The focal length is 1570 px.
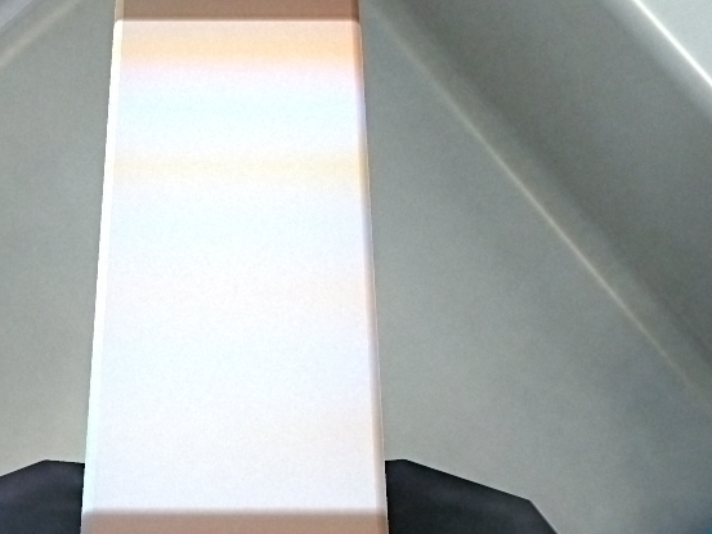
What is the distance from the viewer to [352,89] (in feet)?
0.347

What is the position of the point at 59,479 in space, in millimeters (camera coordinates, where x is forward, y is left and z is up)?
(100, 19, -14)

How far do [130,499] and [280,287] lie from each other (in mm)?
17

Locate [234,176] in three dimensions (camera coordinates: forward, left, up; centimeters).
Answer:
(10.1, 0.8, 0.6)

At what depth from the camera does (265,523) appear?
0.282 ft

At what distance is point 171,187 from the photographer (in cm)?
10.0

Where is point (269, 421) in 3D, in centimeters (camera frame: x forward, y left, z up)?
(9.0, 0.5, -0.9)

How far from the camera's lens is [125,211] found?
0.323ft

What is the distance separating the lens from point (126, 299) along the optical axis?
9.5cm

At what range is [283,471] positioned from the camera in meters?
0.088

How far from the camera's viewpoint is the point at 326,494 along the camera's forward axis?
3.44 inches

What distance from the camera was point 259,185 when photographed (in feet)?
0.329

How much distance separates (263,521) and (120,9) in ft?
0.134

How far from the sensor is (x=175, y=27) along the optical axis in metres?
0.108

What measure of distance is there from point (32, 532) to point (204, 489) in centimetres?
1.3

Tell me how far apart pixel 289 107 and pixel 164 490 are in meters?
0.030
